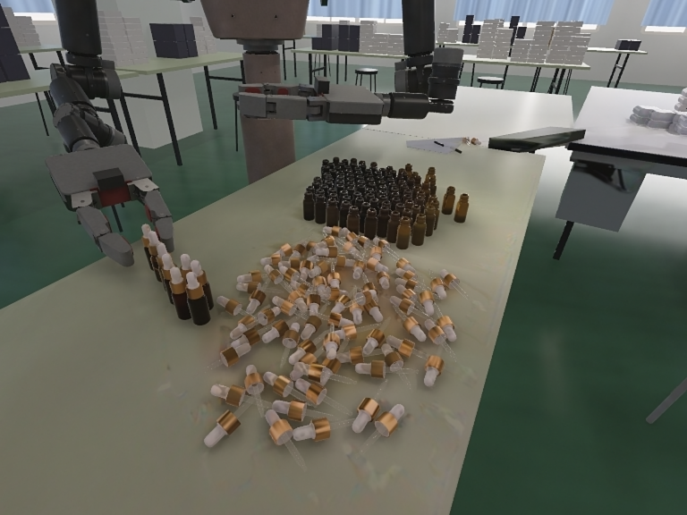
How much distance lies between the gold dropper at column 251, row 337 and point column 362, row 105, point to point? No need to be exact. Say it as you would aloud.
Forty-eight centimetres.
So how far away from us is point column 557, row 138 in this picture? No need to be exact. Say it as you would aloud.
One hundred nineteen centimetres.
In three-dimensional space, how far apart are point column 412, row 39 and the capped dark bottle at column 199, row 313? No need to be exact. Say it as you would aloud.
Eighty-five centimetres.
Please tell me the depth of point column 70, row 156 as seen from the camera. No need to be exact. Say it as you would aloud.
Sixty-seven centimetres.
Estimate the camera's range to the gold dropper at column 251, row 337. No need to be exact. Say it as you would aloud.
Forty-six centimetres.
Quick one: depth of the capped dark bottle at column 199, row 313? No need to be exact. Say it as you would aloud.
Forty-nine centimetres.
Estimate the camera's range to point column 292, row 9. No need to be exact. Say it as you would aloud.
Ninety centimetres.
